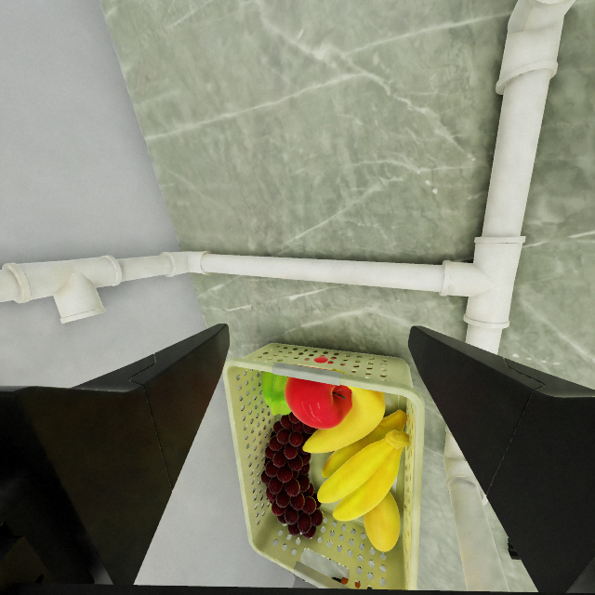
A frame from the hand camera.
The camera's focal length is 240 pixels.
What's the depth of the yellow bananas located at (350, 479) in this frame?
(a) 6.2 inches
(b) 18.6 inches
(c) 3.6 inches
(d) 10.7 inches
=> (d) 10.7 inches
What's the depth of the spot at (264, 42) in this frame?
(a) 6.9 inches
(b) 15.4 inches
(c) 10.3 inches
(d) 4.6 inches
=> (c) 10.3 inches
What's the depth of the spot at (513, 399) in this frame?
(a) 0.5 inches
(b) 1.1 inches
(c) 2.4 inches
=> (c) 2.4 inches
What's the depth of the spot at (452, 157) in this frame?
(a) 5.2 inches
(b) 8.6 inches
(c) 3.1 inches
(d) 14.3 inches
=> (b) 8.6 inches
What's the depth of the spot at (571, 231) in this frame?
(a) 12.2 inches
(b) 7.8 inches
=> (b) 7.8 inches
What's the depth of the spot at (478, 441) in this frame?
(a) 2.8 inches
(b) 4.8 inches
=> (a) 2.8 inches
